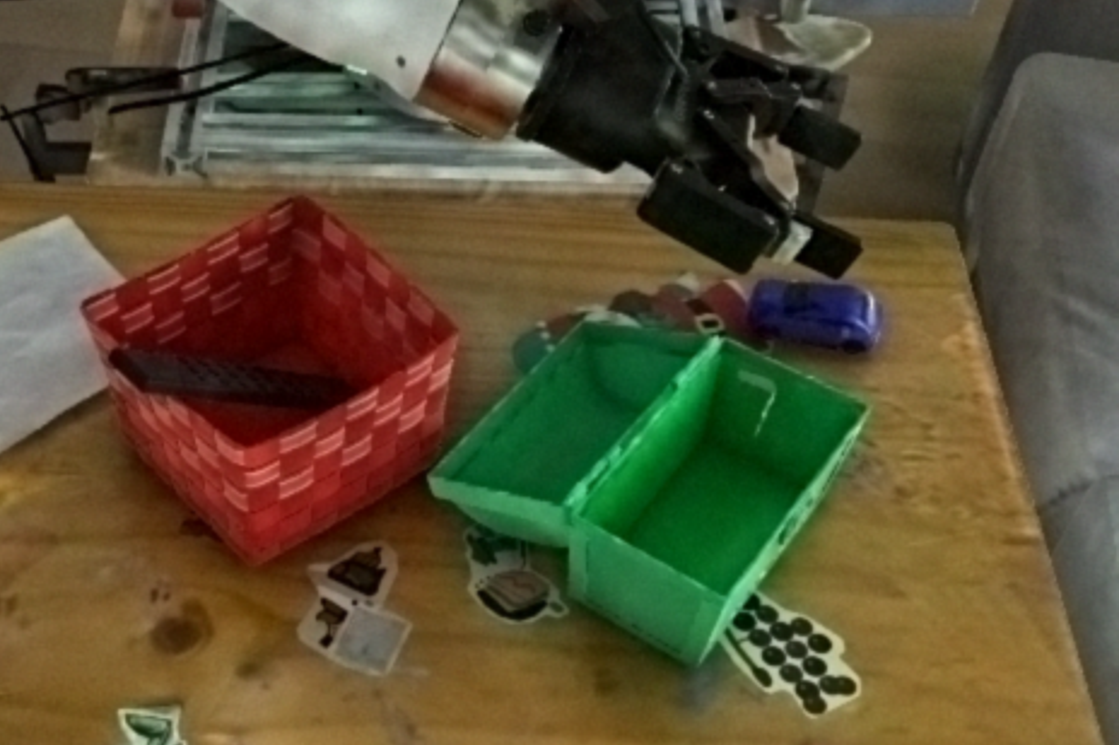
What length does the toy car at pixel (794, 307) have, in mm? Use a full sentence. In real life, the toy car at pixel (794, 307) is about 69 millimeters long.
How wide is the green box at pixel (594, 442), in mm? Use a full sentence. The width across the green box at pixel (594, 442) works out to 153 millimeters.
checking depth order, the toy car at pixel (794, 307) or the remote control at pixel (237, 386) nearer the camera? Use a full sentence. Comparing the toy car at pixel (794, 307) and the remote control at pixel (237, 386), the smaller distance from the camera belongs to the remote control.
